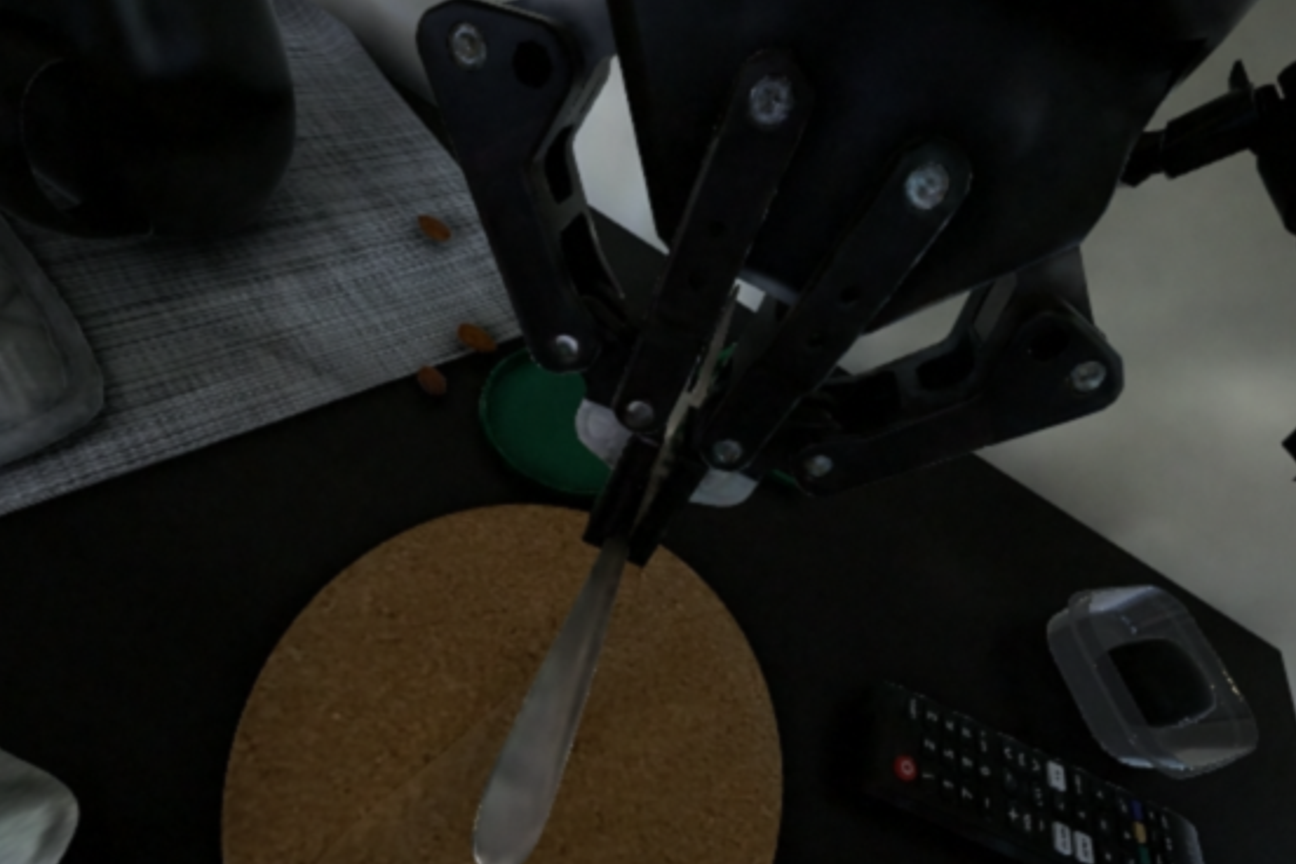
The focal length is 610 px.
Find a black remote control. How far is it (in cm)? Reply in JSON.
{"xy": [900, 761], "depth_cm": 23.8}
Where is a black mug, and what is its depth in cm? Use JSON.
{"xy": [156, 29], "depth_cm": 19.8}
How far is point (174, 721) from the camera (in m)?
0.185
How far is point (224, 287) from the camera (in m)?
0.266
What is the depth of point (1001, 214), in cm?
9.4
